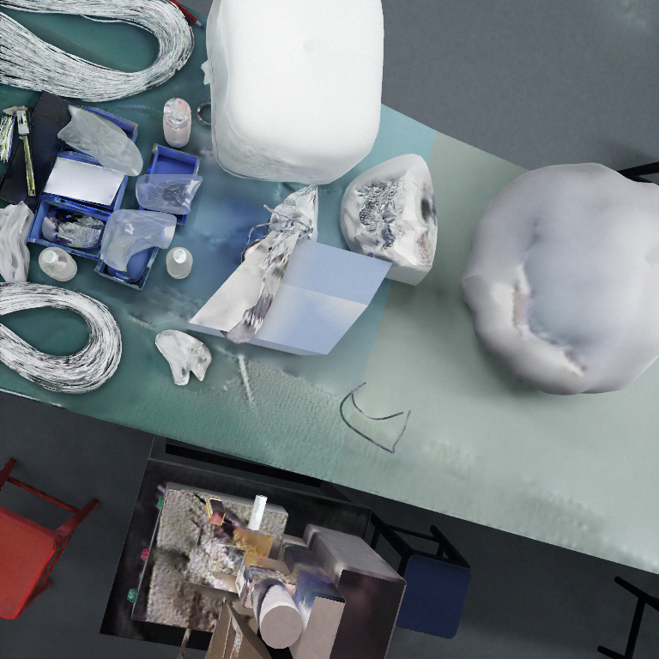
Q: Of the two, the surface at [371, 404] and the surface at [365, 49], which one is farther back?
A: surface at [371, 404]
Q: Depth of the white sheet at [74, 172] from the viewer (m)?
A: 1.6
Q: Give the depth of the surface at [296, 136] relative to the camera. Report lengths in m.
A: 1.5
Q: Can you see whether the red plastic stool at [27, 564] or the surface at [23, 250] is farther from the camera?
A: red plastic stool at [27, 564]
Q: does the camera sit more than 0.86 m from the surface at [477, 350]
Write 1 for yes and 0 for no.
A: 1
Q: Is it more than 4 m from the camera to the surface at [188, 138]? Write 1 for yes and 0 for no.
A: 0
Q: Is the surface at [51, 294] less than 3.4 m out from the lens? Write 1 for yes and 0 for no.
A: 1
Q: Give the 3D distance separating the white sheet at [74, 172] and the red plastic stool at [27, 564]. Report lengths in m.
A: 1.2
